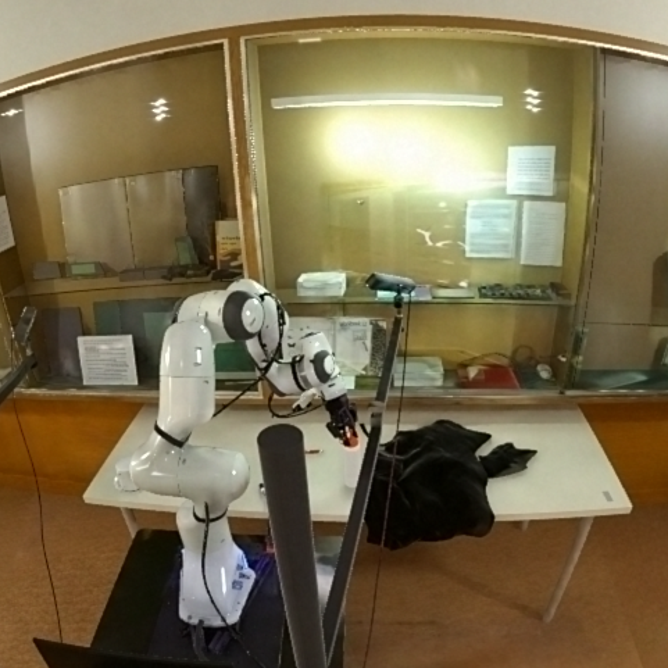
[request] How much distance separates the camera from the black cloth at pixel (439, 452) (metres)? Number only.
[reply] 1.66
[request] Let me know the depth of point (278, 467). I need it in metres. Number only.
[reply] 0.34
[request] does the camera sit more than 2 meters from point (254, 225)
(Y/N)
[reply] N
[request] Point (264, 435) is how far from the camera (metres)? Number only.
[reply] 0.35
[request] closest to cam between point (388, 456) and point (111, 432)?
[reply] point (388, 456)
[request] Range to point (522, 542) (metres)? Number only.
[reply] 2.23
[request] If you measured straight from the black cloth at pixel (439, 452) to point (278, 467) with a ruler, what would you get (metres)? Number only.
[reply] 1.41
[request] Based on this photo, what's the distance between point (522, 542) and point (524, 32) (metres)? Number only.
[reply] 2.17
